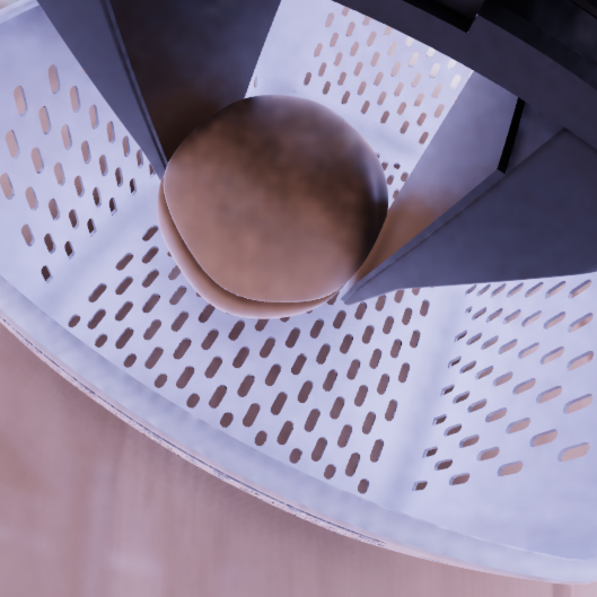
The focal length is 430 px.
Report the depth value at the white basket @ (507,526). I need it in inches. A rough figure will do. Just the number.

3

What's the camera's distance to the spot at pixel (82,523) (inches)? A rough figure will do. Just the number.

4

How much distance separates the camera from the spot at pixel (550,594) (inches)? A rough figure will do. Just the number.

4

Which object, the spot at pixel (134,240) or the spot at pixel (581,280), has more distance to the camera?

spot at pixel (134,240)

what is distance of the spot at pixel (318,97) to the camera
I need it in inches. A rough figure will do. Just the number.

8

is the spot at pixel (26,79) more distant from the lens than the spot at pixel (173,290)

No.

